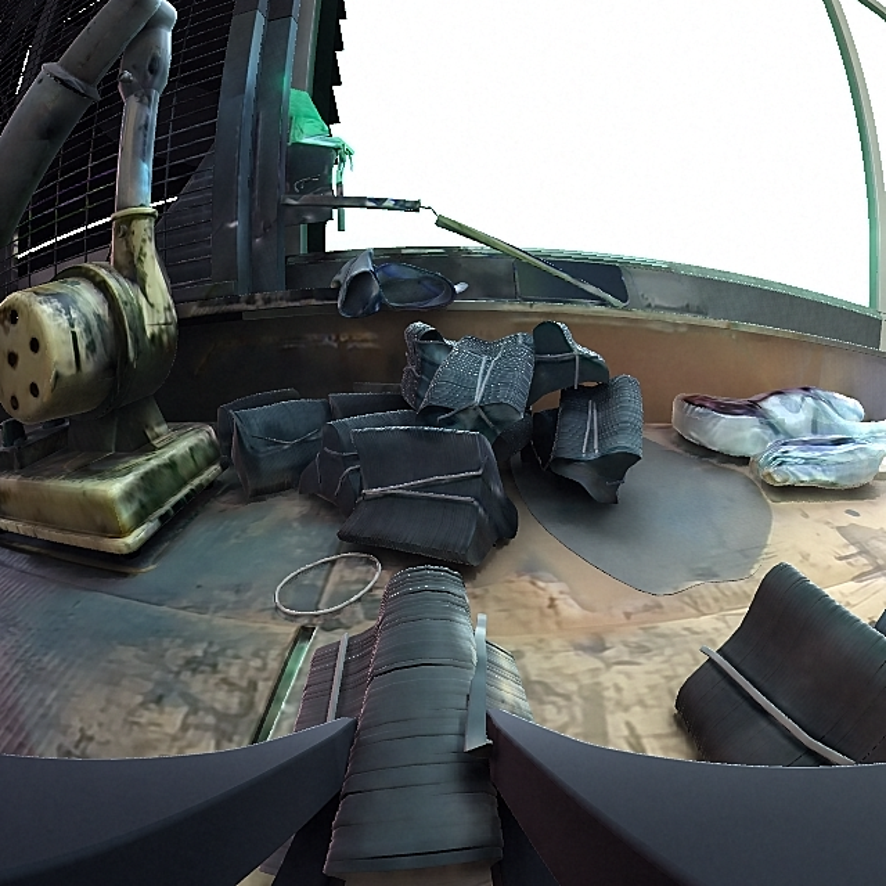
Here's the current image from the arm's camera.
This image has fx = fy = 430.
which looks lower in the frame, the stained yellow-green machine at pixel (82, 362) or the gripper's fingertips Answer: the gripper's fingertips
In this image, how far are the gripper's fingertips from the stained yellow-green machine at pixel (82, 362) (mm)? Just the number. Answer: 303
